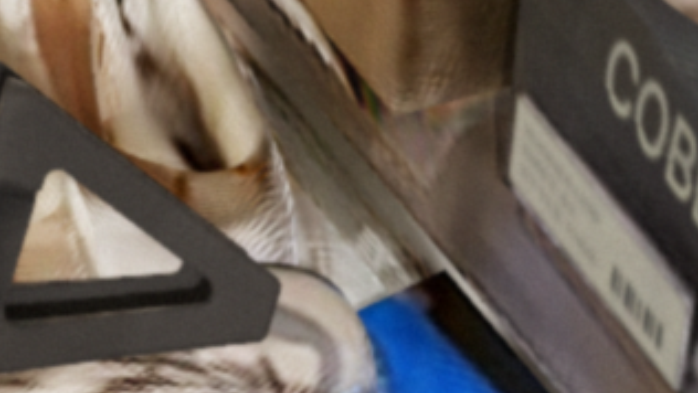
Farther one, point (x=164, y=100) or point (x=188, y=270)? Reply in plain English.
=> Farther: point (x=164, y=100)
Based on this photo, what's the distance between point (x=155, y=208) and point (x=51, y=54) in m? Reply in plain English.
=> Straight line: 0.38 m.
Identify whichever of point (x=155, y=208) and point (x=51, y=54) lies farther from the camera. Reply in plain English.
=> Looks like point (x=51, y=54).
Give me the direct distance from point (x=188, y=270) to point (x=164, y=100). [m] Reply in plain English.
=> Estimated: 0.34 m.
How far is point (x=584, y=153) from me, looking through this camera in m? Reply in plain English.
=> 1.32 m.
